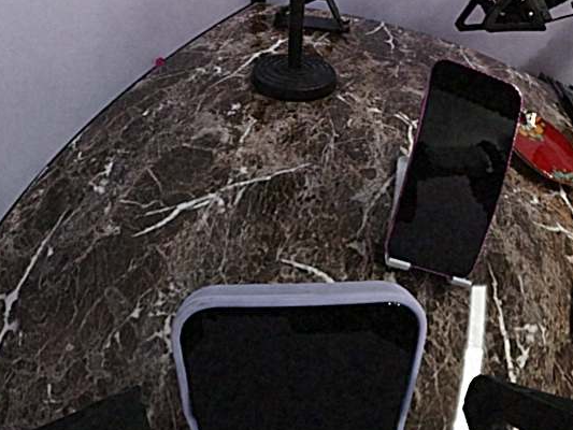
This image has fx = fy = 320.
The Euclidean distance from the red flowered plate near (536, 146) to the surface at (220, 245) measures 432 millimeters.
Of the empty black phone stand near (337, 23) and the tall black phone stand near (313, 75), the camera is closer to the tall black phone stand.
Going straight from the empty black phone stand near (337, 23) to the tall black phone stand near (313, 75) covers 263 millimeters.
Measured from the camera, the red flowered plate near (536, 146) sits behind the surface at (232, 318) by 270 millimeters.
